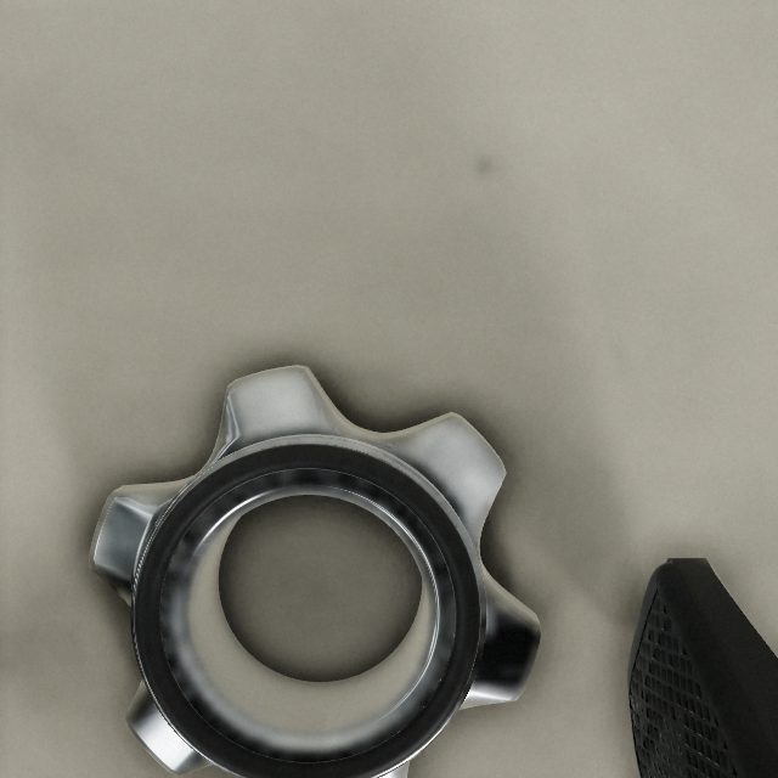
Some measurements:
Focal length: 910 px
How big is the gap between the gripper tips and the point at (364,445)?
2.2cm

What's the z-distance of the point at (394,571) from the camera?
11.3cm

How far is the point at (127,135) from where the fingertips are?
6.3cm

